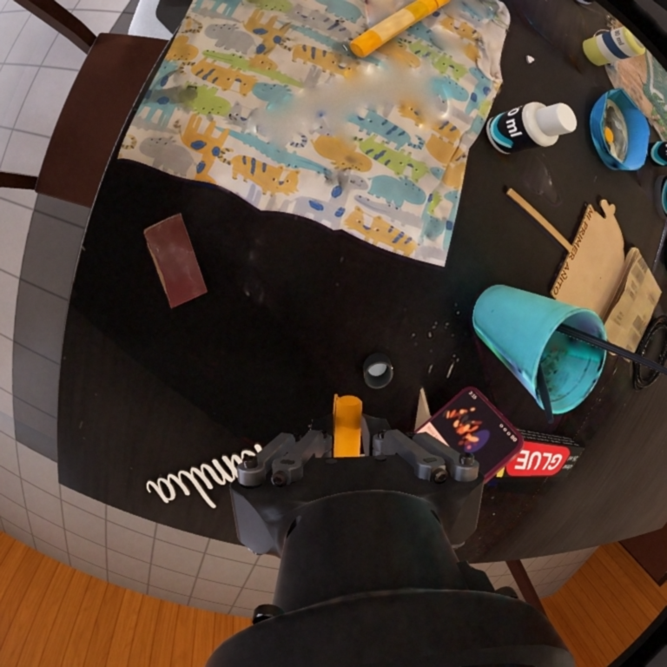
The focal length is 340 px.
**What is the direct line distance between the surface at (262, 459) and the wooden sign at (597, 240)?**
Approximately 38.1cm

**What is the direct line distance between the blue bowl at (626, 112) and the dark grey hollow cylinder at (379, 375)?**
Approximately 42.7cm

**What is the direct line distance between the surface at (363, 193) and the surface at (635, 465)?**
Approximately 69.4cm

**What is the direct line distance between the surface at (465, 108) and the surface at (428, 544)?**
Approximately 30.2cm

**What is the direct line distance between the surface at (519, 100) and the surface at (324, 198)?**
Approximately 21.4cm

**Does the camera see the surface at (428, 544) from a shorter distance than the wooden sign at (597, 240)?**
Yes

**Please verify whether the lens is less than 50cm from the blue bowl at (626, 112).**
Yes

